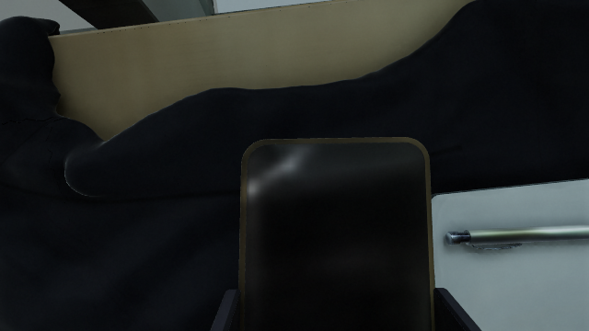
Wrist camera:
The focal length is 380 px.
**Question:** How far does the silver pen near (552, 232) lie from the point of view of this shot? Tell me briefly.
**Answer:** Estimated at 23.4 centimetres.

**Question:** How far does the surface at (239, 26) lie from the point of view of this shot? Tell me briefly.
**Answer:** Estimated at 24.6 centimetres.

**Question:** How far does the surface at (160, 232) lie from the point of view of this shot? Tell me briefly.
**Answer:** Estimated at 22.0 centimetres.

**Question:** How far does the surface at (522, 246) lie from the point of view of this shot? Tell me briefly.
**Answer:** Estimated at 24.2 centimetres.

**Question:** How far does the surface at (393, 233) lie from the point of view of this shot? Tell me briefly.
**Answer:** Estimated at 14.8 centimetres.

